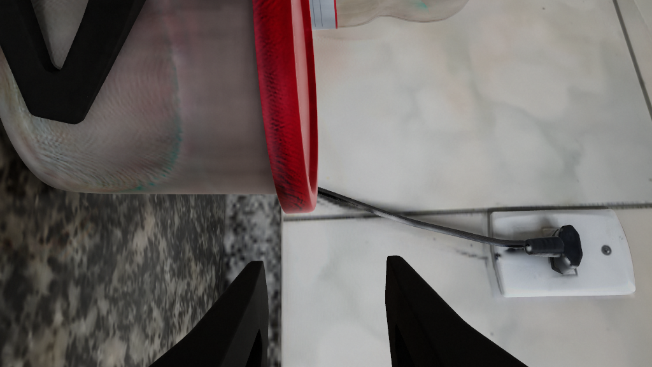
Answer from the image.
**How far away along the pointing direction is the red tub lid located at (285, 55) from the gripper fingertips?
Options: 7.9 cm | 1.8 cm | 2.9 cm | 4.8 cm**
4.8 cm

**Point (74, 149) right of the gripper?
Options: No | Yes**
No

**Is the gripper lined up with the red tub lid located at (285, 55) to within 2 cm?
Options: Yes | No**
No

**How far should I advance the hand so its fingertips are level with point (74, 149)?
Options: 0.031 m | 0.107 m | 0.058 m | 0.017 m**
0.058 m

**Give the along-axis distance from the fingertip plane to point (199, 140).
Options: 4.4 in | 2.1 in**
2.1 in

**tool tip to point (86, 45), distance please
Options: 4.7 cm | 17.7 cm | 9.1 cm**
9.1 cm

